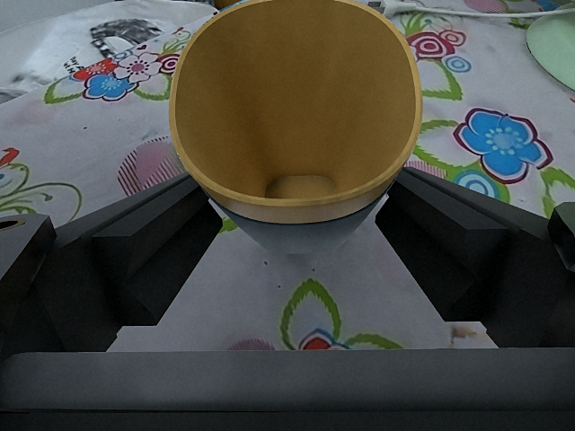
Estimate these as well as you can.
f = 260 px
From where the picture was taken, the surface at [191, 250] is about 78mm away.
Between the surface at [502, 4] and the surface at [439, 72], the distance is 189mm.
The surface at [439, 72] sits 265mm from the camera.
